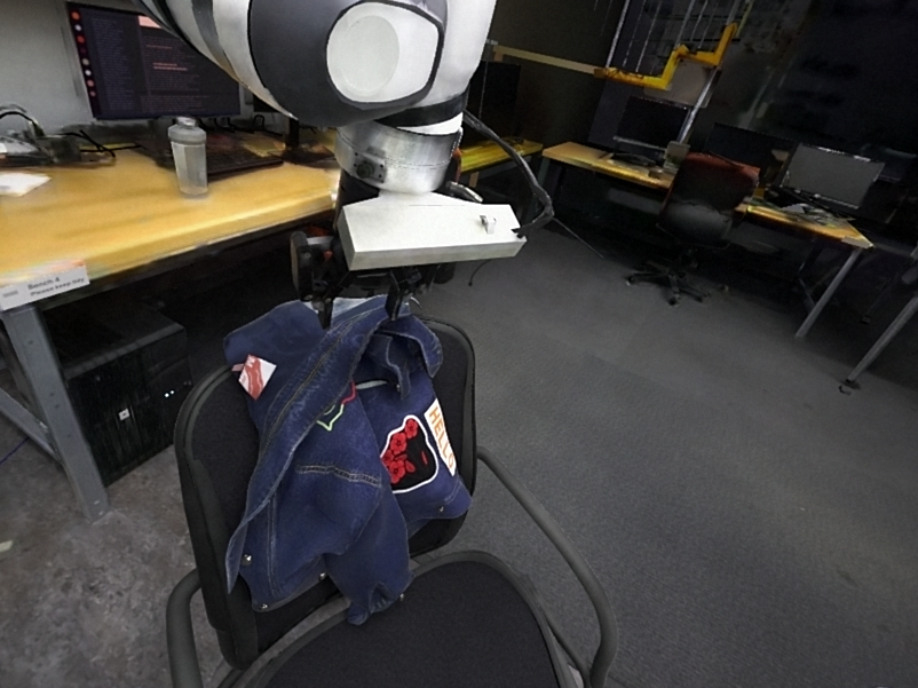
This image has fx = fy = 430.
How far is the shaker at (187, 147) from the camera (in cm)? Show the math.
True span ≈ 23.7 cm
Edge pixels: (186, 115), (189, 193)
Span in pixels = √((189 − 186)² + (193 − 115)²) = 78 px
Distance = focal length × true span / span in pixels = 430 × 23.7 / 78 = 130.7 cm
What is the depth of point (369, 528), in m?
0.62
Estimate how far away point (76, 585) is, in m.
1.10
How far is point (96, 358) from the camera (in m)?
1.16
